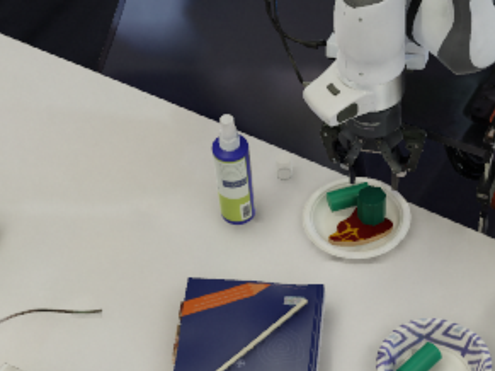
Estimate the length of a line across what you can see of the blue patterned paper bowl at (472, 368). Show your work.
Real size ≈ 14.9 cm
Edges: (376, 366), (491, 366)
Apparent size = 491 - 376 = 115 px
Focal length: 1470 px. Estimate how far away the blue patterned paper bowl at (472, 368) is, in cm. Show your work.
Depth = focal length × real size / apparent size = 1470 × 14.9 / 115 = 190.5 cm
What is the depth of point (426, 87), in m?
2.06
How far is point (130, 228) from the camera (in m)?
2.09
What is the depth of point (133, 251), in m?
2.07
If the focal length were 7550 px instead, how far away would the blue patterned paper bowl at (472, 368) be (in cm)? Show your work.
Depth = focal length × real size / apparent size = 7550 × 14.9 / 115 = 978.2 cm
